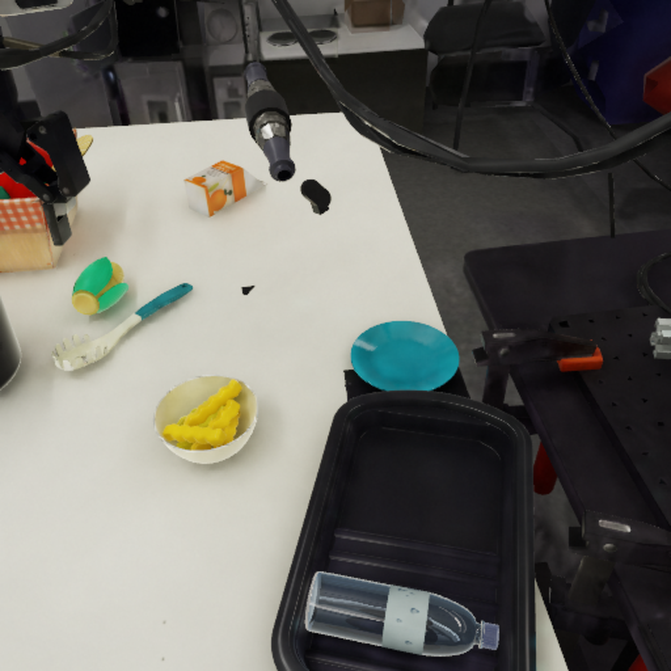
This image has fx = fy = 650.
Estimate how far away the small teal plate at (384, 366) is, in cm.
60.2
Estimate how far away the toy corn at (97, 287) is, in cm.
63.5
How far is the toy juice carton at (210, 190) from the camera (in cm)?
82.5
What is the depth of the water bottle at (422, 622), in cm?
38.7
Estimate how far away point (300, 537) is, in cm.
44.2
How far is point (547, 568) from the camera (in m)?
1.202
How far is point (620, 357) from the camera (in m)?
0.562
